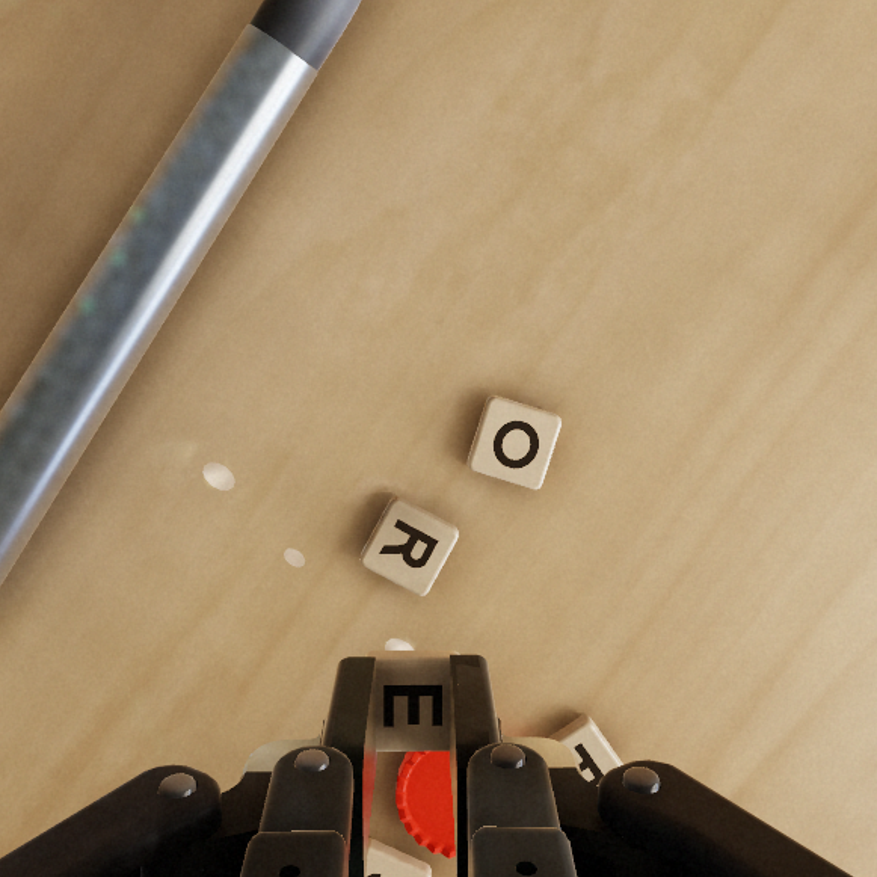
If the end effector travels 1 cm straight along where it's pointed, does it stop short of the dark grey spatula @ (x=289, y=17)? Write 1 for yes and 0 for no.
1
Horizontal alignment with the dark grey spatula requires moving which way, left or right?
From the hand's current position, the dark grey spatula is to the left.
